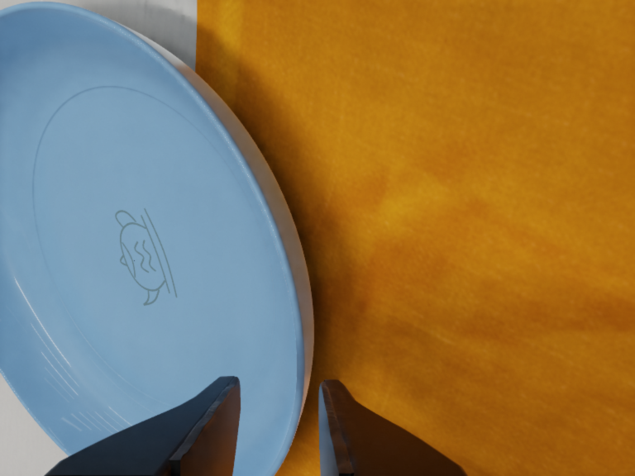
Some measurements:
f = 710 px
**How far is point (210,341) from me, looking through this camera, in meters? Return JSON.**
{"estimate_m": 0.279}

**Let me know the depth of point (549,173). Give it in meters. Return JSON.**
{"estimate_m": 0.187}

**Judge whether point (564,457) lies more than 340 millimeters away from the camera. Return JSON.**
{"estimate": false}

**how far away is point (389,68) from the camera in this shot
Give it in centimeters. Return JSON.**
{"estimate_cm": 20.3}

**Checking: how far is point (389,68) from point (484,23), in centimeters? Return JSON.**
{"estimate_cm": 3.0}

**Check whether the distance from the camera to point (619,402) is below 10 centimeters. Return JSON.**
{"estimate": false}

